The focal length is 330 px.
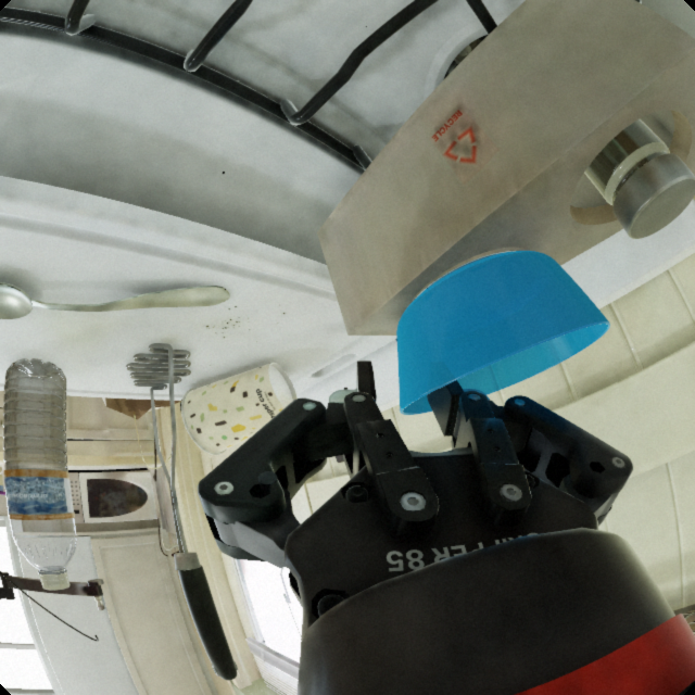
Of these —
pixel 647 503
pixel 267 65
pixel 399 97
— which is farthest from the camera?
pixel 647 503

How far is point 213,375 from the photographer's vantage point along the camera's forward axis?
345mm

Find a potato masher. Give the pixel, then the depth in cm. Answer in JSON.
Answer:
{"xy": [207, 632], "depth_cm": 19.0}

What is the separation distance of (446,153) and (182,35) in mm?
143

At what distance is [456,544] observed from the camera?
0.064m

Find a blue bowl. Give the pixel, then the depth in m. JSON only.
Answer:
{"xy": [468, 313], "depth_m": 0.123}

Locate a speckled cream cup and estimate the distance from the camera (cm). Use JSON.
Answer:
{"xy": [214, 404], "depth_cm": 32.5}

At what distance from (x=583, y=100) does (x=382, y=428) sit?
13.4 cm

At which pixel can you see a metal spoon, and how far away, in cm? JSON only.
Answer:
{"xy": [182, 298], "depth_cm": 19.7}

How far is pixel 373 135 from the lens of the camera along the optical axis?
0.197 metres

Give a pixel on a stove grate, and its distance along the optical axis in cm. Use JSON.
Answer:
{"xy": [210, 40], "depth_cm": 8.0}

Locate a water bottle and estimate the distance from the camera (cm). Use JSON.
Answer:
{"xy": [25, 450], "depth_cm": 16.3}

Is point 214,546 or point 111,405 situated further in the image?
point 214,546

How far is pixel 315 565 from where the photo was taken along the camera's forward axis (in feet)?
0.197

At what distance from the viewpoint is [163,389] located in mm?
333

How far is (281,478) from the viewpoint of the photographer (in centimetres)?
10.4

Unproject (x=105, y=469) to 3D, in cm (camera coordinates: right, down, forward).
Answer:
(-112.9, 57.1, 120.0)

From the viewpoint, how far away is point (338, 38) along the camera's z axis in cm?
12.7

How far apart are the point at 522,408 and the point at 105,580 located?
6.175 ft

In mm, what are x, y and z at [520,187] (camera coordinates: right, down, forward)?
(62, -58, 99)

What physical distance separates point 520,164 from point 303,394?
1.493ft

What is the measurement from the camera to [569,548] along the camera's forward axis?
34mm

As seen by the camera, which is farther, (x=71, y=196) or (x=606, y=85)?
(x=71, y=196)
